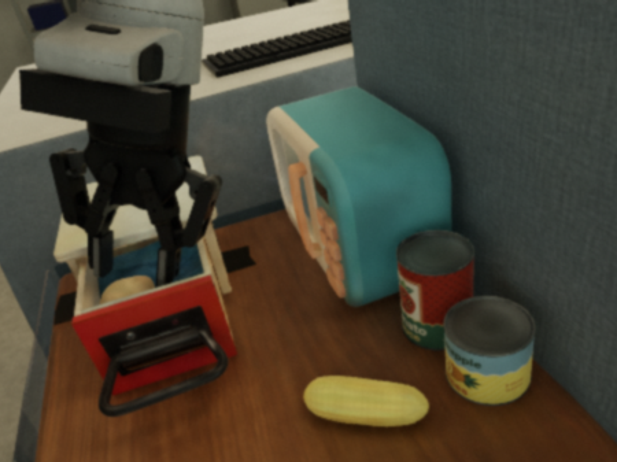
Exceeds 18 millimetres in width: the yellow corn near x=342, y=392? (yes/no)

yes

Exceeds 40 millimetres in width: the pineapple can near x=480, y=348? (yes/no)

yes

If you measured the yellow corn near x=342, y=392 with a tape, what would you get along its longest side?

around 91 millimetres

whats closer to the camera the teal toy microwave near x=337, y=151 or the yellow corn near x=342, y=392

the yellow corn

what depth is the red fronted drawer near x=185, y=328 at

around 450 millimetres

